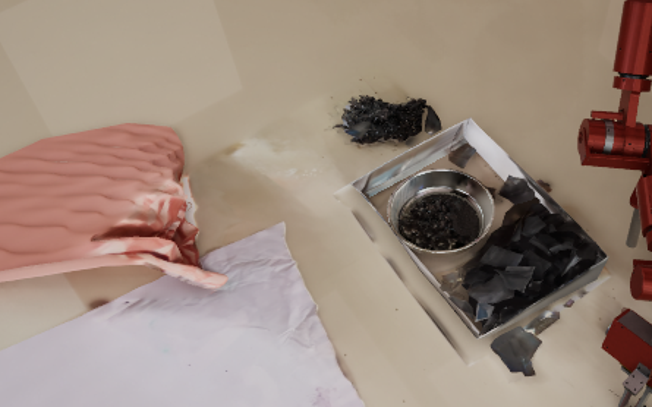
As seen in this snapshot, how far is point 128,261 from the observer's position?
1793mm

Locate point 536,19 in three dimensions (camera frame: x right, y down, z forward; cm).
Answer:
(50.6, -44.1, 218.1)

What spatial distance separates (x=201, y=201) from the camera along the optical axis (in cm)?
198.1

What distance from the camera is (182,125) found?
2124 mm

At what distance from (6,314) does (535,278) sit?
1.064 m

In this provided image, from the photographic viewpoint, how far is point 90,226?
1.870 meters

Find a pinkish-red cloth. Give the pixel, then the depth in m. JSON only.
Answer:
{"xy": [41, 204], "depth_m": 1.947}

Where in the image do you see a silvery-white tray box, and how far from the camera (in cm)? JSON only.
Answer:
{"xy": [428, 154], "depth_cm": 196.2}

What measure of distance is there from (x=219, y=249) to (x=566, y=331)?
71.5 cm

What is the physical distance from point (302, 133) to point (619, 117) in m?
0.783

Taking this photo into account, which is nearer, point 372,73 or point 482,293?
point 482,293

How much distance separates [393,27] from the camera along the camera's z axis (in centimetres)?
222.9

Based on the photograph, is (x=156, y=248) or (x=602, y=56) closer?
(x=156, y=248)

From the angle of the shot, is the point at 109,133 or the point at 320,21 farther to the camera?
the point at 320,21

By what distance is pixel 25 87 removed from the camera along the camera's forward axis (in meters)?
2.270

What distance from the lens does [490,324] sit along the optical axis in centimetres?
167.4

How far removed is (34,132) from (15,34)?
0.374 m

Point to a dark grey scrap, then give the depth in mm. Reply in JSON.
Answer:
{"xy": [507, 349], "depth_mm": 1667}

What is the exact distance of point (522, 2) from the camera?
2.223 metres

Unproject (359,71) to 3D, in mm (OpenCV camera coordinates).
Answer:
(80, -314, 2155)
